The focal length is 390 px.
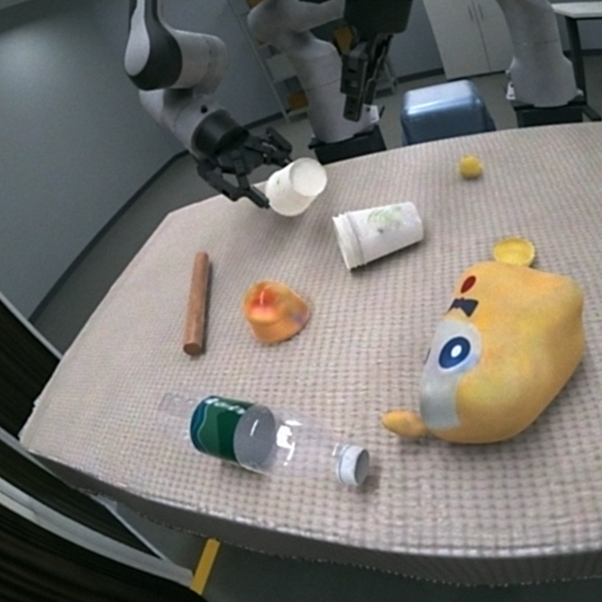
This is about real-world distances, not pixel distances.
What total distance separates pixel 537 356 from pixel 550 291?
5.0cm

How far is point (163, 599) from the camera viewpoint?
2.089ft

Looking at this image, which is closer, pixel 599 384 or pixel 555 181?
pixel 599 384

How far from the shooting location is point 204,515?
1.135ft

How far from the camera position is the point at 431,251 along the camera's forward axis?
1.560ft

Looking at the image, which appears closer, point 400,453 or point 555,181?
point 400,453

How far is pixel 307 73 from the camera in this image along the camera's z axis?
0.798 meters

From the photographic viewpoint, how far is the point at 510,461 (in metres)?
0.260

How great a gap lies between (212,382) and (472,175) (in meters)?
0.483

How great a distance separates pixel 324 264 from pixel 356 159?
0.347 m

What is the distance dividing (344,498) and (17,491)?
2.404 feet

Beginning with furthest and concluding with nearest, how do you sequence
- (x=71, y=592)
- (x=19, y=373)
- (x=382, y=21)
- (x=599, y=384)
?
1. (x=19, y=373)
2. (x=71, y=592)
3. (x=382, y=21)
4. (x=599, y=384)

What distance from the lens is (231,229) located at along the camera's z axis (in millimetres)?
771

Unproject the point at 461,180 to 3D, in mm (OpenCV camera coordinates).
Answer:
(250, -192, 569)

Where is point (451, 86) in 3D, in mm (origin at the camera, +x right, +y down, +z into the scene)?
(375, -547, 851)

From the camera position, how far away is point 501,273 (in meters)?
0.273

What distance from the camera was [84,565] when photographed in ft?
1.751
